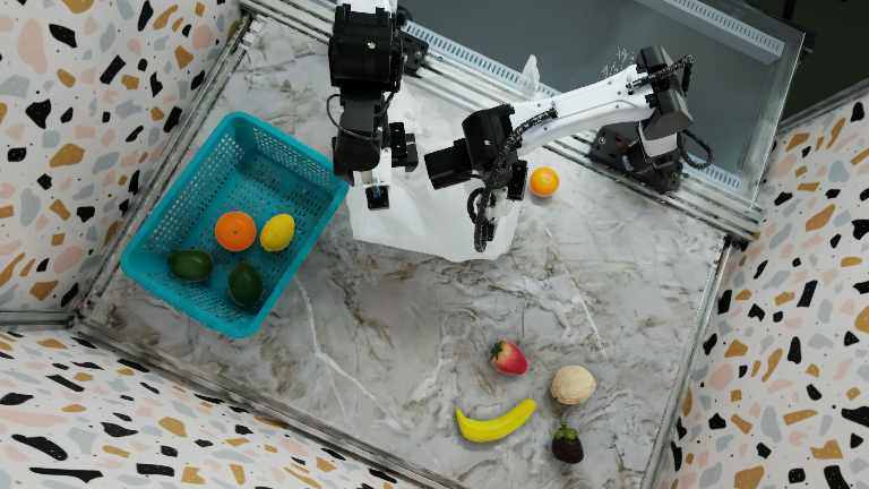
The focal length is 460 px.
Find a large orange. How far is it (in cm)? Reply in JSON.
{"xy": [234, 230], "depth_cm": 85.7}
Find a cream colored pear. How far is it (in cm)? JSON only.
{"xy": [581, 386], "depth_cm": 87.4}
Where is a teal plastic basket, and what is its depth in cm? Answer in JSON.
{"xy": [134, 265], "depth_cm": 79.2}
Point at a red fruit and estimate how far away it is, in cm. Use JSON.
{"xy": [512, 363], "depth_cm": 88.1}
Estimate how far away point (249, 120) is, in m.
0.841
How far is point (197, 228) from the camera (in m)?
0.900
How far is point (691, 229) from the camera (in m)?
1.017
